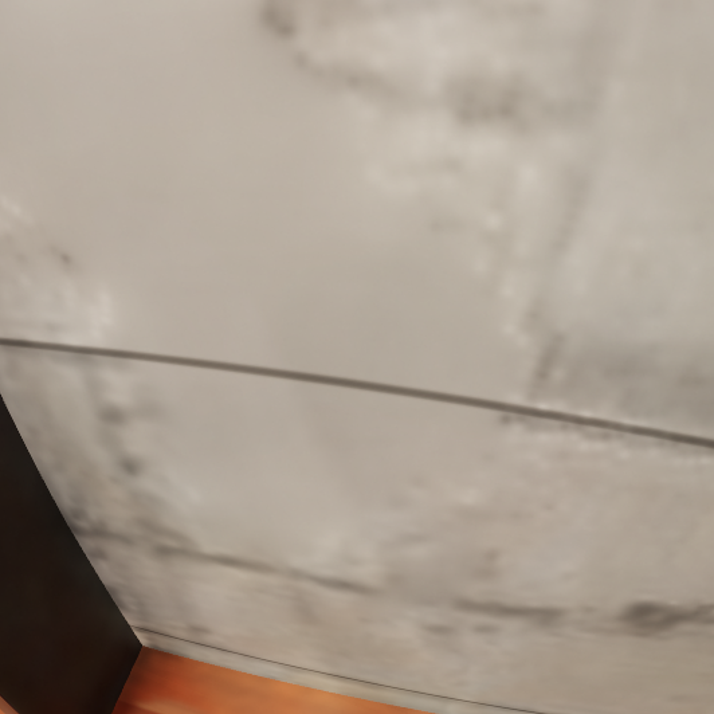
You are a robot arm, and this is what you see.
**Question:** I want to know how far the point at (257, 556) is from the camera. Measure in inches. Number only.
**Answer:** 4.8

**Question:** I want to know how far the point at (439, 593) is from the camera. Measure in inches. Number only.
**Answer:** 4.6

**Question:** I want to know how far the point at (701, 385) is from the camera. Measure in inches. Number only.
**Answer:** 2.9

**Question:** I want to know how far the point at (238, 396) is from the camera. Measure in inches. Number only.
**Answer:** 3.7

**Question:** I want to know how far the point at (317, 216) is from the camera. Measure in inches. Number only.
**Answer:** 2.8

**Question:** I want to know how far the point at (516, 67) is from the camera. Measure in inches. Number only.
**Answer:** 2.2

